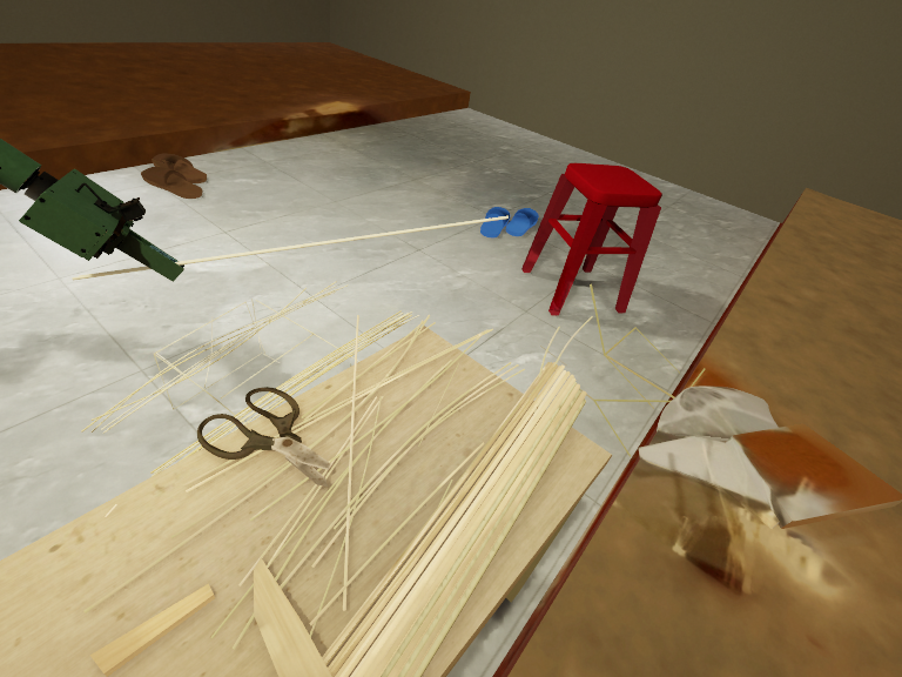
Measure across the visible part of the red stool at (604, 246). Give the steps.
Real size: about 37.9 cm
Opposite edges: (540, 224), (643, 260)
Apparent size = sqrt((643 - 540)^2 + (260 - 224)^2) = 109 px
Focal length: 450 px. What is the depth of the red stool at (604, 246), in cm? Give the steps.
Depth = focal length * real size / apparent size = 450 * 37.9 / 109 = 156.5 cm
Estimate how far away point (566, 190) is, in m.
1.551
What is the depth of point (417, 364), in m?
0.676
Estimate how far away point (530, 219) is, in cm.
208.4
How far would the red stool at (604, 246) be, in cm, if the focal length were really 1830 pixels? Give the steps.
Depth = focal length * real size / apparent size = 1830 * 37.9 / 109 = 636.3 cm
